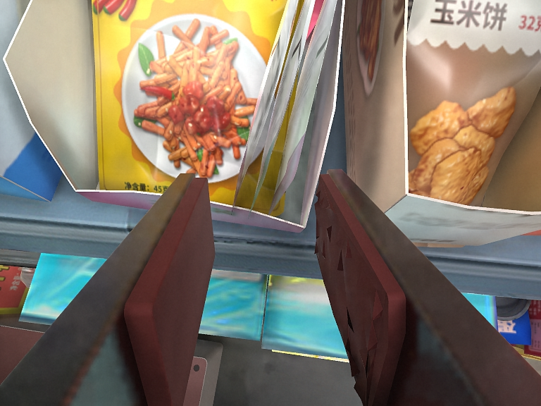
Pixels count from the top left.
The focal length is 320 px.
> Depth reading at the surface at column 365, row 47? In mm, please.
181 millimeters
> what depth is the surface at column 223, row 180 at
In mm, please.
198 millimeters
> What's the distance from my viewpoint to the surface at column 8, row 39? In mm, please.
157 millimeters
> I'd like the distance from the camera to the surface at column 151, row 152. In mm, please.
197 millimeters
